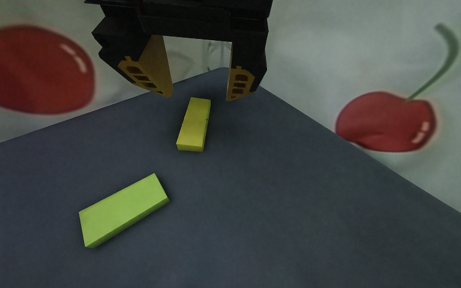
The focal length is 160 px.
Input: How wide is the yellow long block at (186,141) where the fingers would close on it?
A) 0.109 m B) 0.032 m C) 0.059 m D) 0.201 m
Output: B)
Input: Edge to edge, how wide is the light green block at (93,228)?
A) 0.066 m B) 0.031 m
Output: B)
